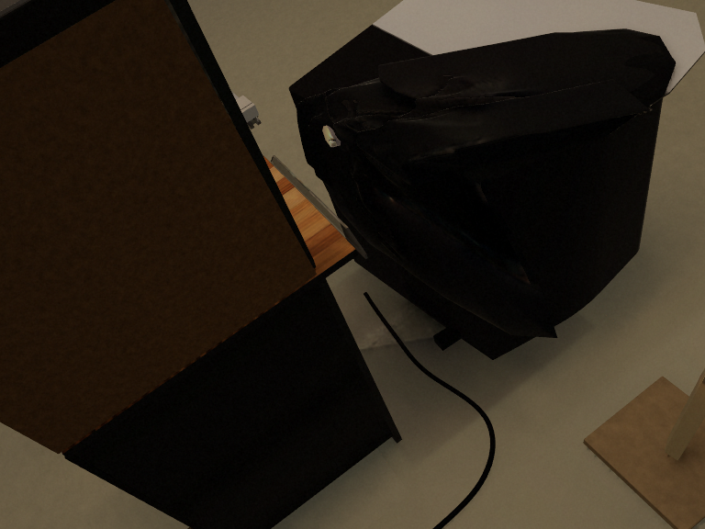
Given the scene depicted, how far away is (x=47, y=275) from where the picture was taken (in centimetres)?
44.8

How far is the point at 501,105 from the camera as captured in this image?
71.9 cm

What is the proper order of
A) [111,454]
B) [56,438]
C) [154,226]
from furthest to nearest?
[111,454] > [56,438] > [154,226]

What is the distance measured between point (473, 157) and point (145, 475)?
1.843ft

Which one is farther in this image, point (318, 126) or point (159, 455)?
point (318, 126)

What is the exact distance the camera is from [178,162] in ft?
1.498

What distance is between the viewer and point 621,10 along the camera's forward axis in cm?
86.3

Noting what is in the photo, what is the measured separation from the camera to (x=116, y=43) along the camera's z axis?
37.6cm

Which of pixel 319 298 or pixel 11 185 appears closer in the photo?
pixel 11 185

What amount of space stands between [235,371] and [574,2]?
75.7 centimetres

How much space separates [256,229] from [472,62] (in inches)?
17.13

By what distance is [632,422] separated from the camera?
97.4cm

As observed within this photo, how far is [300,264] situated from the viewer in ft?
2.022

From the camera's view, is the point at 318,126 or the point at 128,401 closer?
the point at 128,401

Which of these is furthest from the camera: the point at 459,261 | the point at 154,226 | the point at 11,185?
the point at 459,261

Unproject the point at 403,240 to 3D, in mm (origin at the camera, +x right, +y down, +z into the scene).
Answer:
(83, -40, 945)

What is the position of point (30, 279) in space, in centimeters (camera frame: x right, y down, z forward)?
(-26.2, 1.2, 44.1)

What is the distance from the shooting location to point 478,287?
33.96 inches

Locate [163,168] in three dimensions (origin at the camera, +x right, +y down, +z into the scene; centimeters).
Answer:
(-15.5, -7.9, 45.2)

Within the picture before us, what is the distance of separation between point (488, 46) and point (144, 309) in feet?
1.971

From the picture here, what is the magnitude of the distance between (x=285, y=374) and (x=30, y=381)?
309mm

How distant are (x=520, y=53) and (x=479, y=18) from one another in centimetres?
18.2

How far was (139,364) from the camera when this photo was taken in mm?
566
